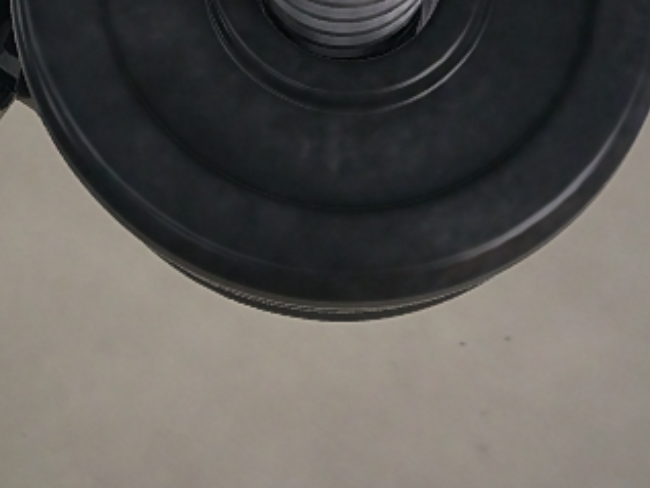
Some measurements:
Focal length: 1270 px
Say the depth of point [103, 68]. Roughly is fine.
Approx. 7 inches.
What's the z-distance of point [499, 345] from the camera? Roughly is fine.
Approx. 20 inches.
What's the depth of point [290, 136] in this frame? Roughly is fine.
Approx. 7 inches.
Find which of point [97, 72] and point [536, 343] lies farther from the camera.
Point [536, 343].
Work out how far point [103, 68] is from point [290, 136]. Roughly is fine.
Approx. 1 inch.
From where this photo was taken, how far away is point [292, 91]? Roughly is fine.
Approx. 7 inches.
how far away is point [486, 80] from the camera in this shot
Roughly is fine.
Approx. 7 inches.
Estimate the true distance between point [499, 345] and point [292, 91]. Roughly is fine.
Approx. 14 inches.
